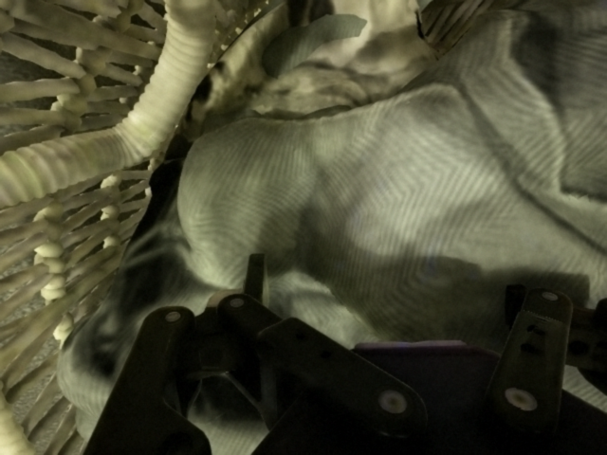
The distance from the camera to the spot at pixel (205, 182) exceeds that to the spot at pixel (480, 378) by 8.3 centimetres.
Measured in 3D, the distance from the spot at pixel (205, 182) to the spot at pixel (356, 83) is 14.5 centimetres.
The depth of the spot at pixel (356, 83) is 25.2 centimetres.
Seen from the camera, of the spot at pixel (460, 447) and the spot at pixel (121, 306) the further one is the spot at pixel (121, 306).
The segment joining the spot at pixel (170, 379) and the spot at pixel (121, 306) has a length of 10.5 centimetres.
